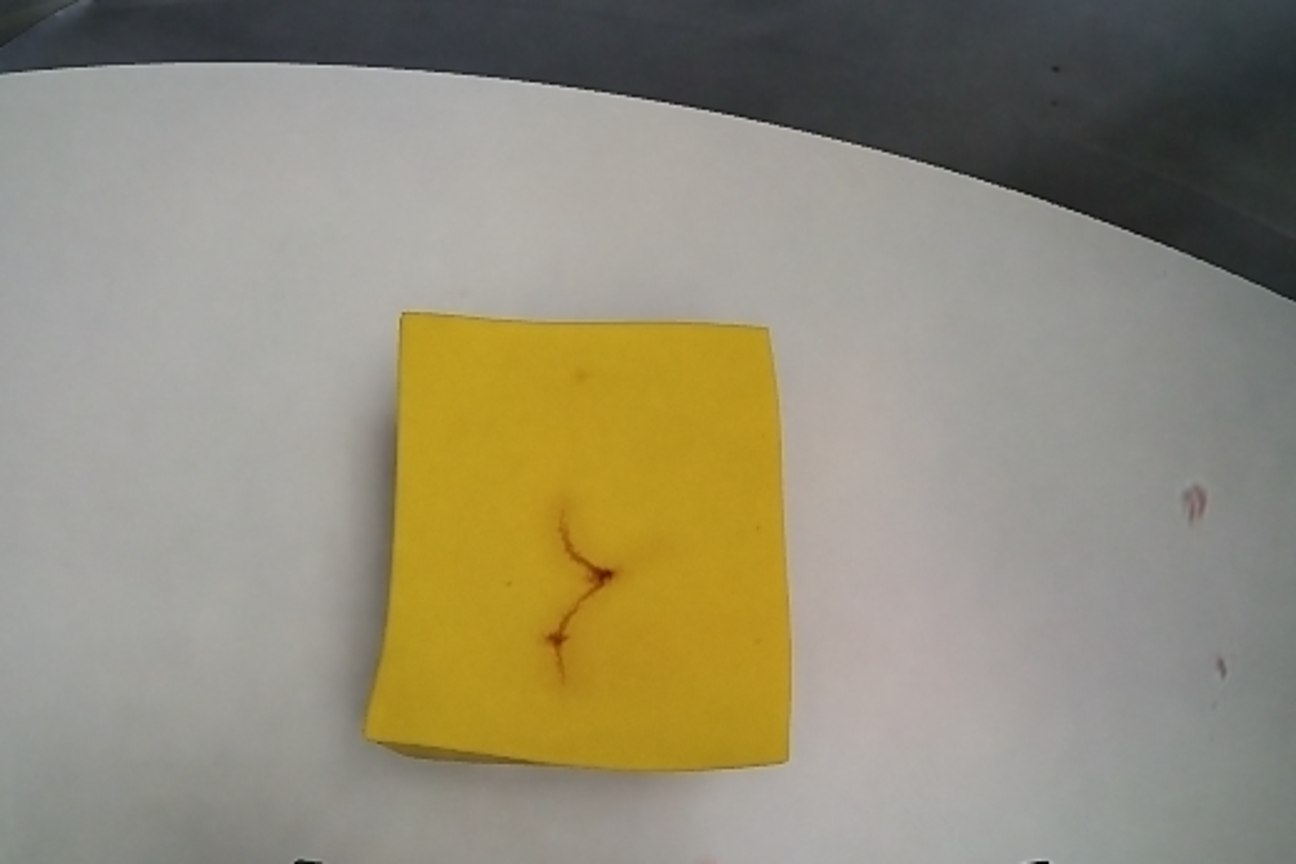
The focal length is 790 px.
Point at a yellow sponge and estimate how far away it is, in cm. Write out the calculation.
Location: (553, 533)
Edge pixels: (392, 537), (786, 551)
Apparent size = √((786 − 392)² + (551 − 537)²) = 394 px
Real size ≈ 9.7 cm
Depth = focal length × real size ÷ apparent size = 790 × 9.7 ÷ 394 = 19.4 cm
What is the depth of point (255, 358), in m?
0.259
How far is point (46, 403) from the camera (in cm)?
24.3
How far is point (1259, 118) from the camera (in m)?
0.494
